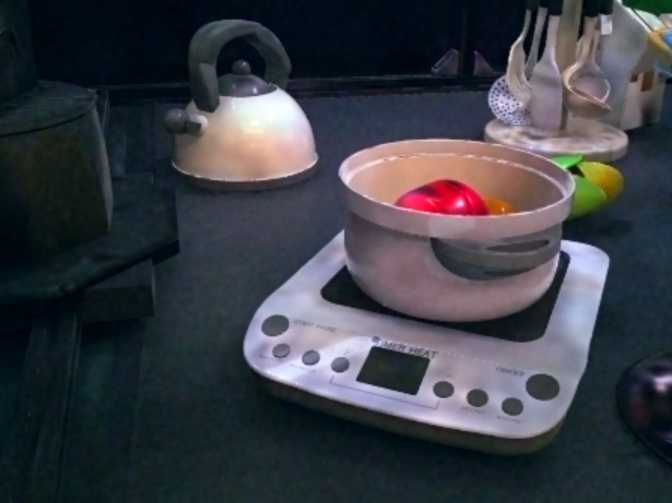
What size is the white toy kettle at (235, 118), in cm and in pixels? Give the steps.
Real size ≈ 13.4 cm
Edges: (215, 21), (251, 190)
Size in the image = √((251 − 215)² + (190 − 21)²) = 173 px
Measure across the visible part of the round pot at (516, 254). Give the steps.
Real size ≈ 10.2 cm
Edges: (344, 230), (562, 230)
Size in the image = 562 − 344 = 218 px
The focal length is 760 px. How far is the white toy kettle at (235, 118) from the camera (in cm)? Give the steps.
Distance from the camera = focal length × real size / size in the image = 760 × 13.4 / 173 = 58.9 cm
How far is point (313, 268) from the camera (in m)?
0.41
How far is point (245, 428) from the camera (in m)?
0.34
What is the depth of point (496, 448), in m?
0.31
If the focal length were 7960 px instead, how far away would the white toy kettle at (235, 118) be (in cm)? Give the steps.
Distance from the camera = focal length × real size / size in the image = 7960 × 13.4 / 173 = 616.6 cm
